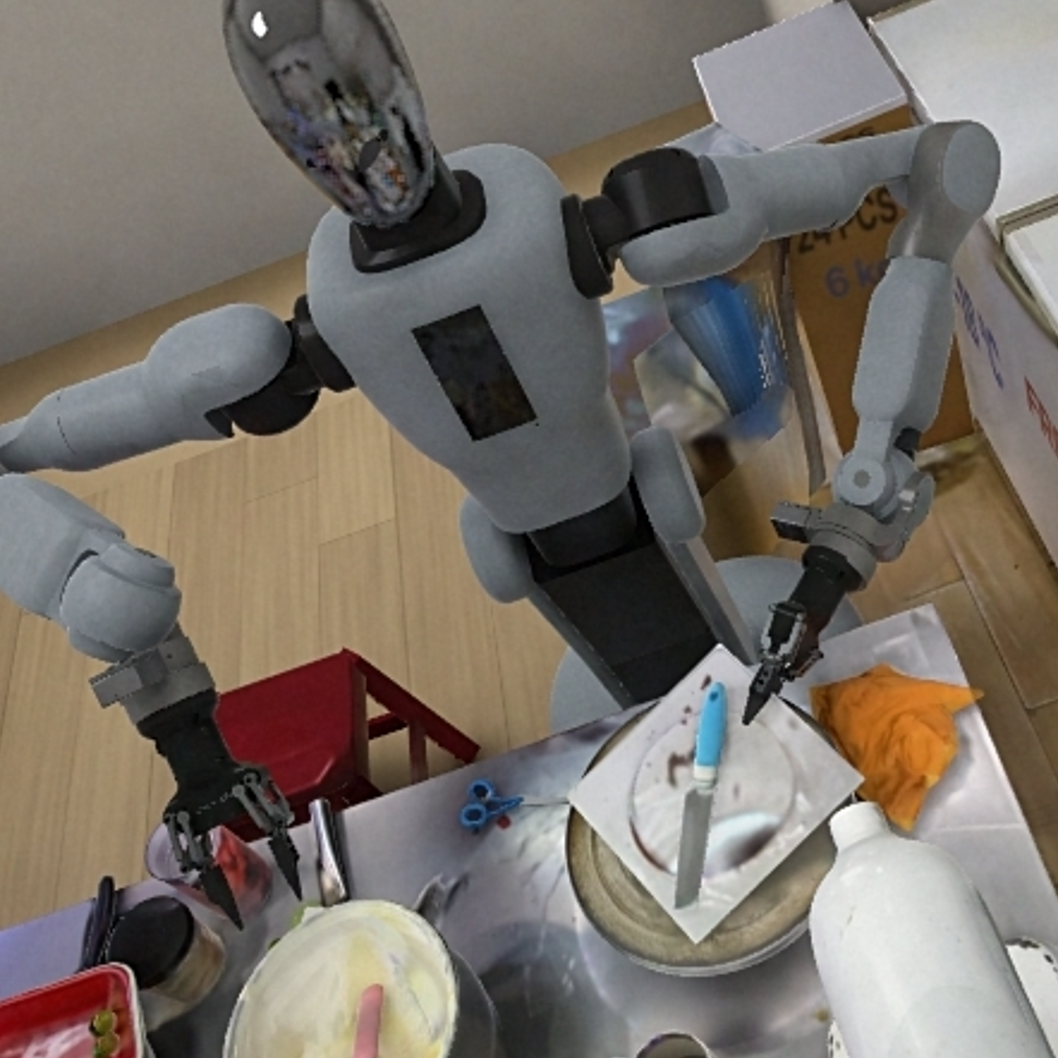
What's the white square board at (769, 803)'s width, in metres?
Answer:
0.22 m
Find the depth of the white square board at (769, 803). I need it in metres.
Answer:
1.25 m
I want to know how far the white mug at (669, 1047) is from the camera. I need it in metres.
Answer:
1.23 m
